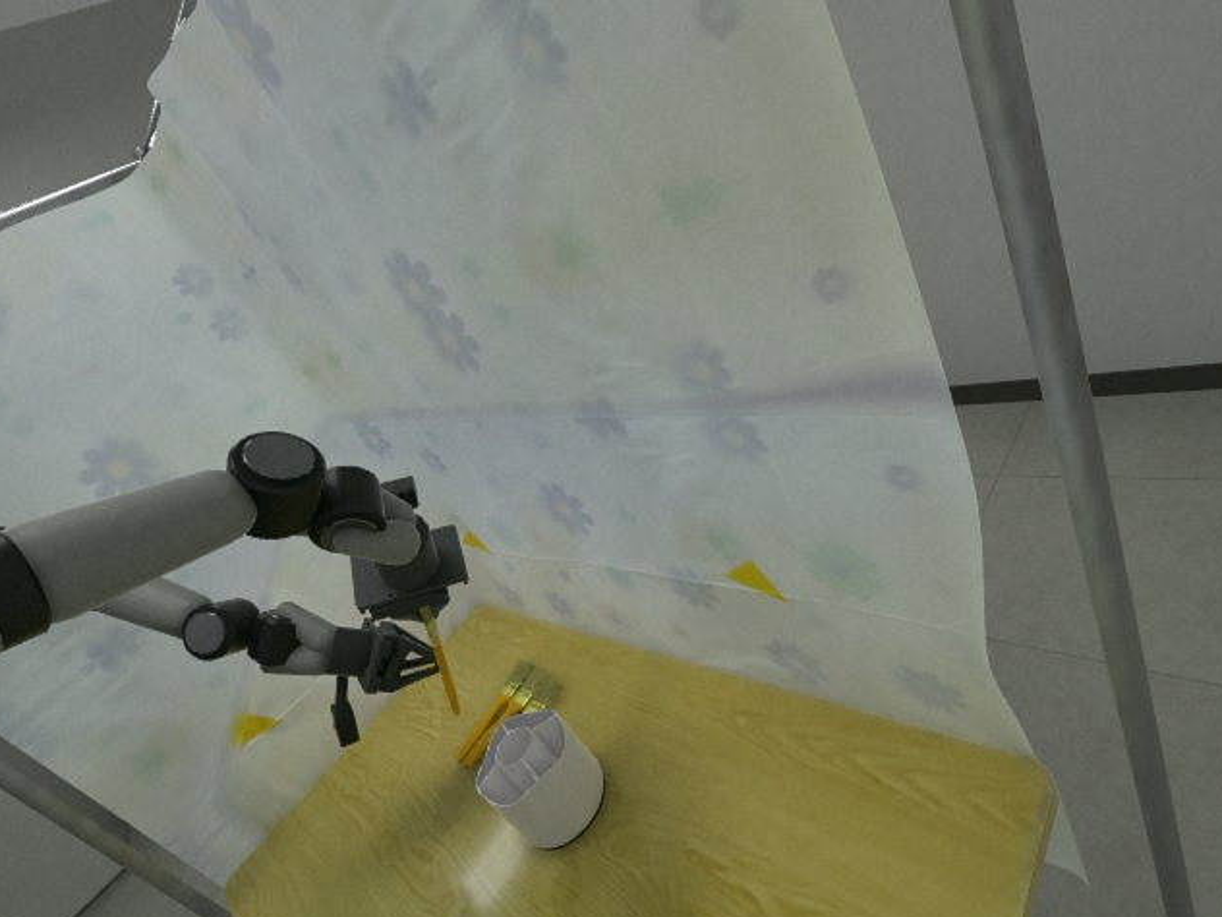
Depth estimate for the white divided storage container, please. Somewhere near 733 millimetres.
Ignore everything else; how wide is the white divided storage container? Best guess: 161 millimetres.
